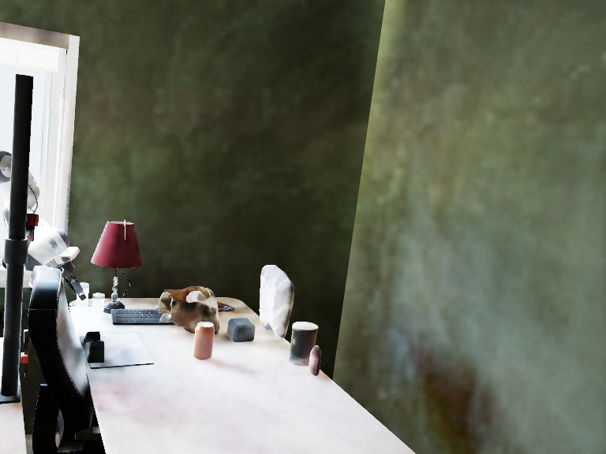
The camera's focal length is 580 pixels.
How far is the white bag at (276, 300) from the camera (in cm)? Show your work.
Real size ≈ 26.1 cm
Edges: (275, 334), (278, 267)
Size in pixels = sqrt((278 - 275)^2 + (334 - 267)^2) = 67 px
Distance from the camera = focal length * real size / size in pixels = 580 * 26.1 / 67 = 225.9 cm
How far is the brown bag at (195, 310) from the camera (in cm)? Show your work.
Real size ≈ 22.7 cm
Edges: (158, 310), (217, 310)
Size in pixels = 217 - 158 = 59 px
Distance from the camera = focal length * real size / size in pixels = 580 * 22.7 / 59 = 223.2 cm
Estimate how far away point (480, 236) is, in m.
2.231
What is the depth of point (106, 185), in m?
2.465
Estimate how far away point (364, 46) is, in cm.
287.6
